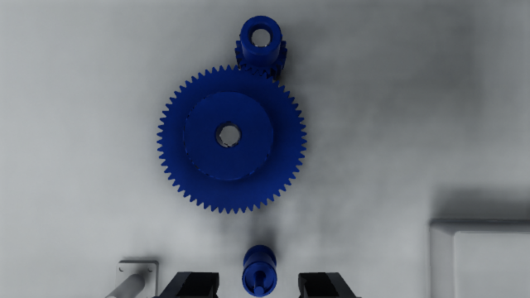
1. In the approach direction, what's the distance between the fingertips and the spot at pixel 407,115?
0.013 metres.
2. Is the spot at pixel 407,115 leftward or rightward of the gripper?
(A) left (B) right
B
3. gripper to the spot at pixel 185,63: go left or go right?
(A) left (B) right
A
